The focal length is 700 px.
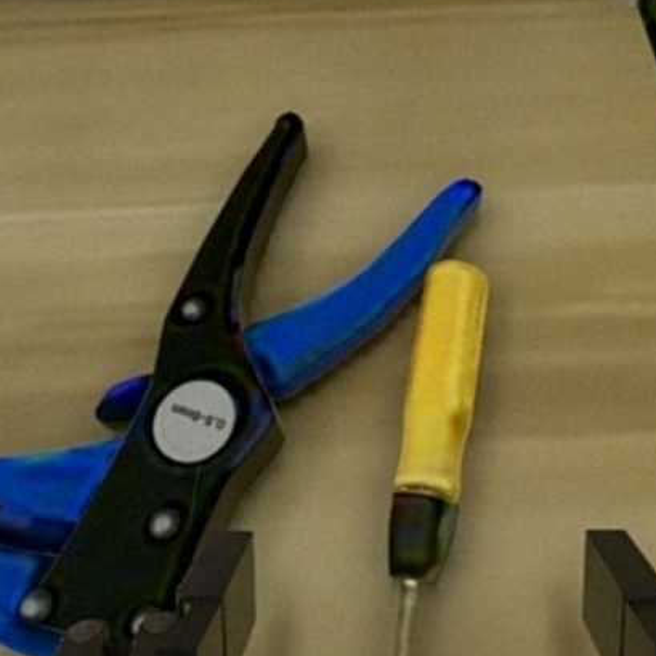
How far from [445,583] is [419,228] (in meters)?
0.101

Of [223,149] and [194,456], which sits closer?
[194,456]

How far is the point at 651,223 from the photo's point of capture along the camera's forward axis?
0.225 m

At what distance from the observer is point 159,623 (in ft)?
0.349

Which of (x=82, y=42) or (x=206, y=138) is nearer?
(x=206, y=138)

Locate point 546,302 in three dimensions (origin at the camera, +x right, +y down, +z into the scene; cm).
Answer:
(6.9, -0.8, 21.5)

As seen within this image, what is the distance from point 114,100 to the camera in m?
0.277

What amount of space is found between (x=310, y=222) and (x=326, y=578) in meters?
0.114

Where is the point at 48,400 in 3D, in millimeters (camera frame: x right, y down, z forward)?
(-81, 21, 217)

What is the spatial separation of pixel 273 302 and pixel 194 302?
0.030m

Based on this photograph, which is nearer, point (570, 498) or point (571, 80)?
point (570, 498)

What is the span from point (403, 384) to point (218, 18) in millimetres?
186

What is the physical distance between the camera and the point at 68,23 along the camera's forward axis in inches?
11.91

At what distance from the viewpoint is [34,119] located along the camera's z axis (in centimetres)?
27.5

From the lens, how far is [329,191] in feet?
0.804

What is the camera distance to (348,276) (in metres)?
0.227

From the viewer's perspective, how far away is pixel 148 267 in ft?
0.776

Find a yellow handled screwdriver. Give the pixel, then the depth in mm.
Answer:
(456, 355), 190 mm
